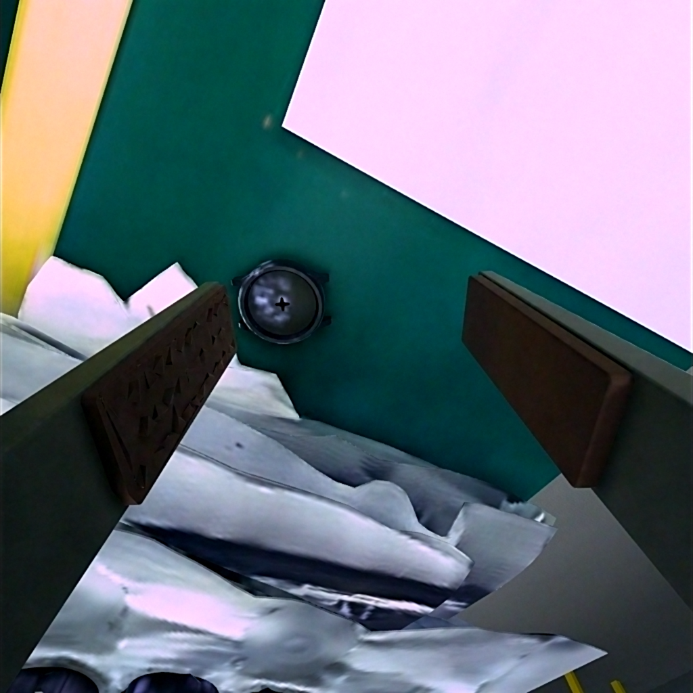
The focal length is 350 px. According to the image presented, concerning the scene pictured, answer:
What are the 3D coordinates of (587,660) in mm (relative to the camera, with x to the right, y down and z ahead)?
(141, 184, 204)

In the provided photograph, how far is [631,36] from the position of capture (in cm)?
15.6

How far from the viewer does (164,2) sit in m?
0.147

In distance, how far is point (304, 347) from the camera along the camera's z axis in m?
0.221

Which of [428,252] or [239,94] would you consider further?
[428,252]

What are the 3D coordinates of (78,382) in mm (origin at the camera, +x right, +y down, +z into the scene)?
(-35, 5, 45)

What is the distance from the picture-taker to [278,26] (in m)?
0.152

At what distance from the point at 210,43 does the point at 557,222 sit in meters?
0.191

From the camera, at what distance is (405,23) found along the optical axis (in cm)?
15.1

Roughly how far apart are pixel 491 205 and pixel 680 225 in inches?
4.33

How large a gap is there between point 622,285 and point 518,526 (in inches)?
6.08

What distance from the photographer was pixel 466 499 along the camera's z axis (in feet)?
0.761

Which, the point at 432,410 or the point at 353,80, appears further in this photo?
the point at 432,410

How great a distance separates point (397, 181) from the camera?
0.179m

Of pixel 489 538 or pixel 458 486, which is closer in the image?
pixel 489 538

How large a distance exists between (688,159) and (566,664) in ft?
0.950

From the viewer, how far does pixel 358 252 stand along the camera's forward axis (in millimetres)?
196

